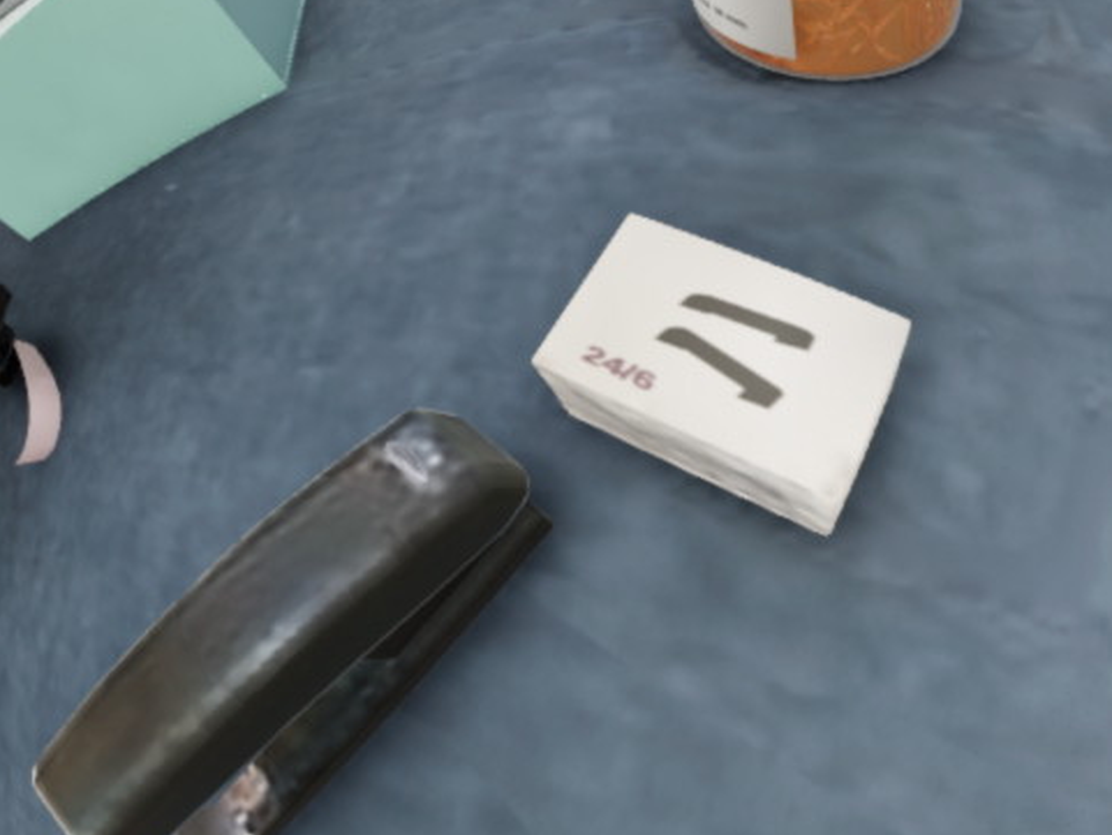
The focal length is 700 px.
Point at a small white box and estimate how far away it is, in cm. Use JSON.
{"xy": [757, 387], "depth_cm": 11.4}
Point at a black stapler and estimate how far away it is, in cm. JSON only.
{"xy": [421, 537], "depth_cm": 11.0}
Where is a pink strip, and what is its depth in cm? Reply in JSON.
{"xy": [38, 385], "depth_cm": 21.7}
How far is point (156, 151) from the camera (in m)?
0.265
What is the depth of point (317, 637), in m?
0.100
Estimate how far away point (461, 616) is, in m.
0.132
